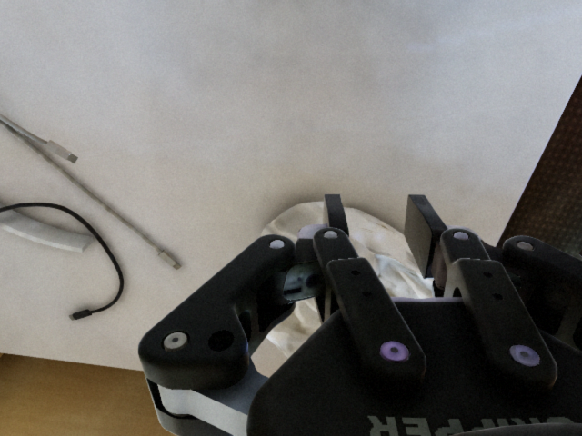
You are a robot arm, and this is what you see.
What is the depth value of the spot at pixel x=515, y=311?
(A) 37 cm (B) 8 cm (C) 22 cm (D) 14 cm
(B)
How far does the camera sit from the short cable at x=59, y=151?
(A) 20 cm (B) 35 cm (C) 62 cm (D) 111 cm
(B)
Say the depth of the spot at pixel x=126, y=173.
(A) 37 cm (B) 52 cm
(A)
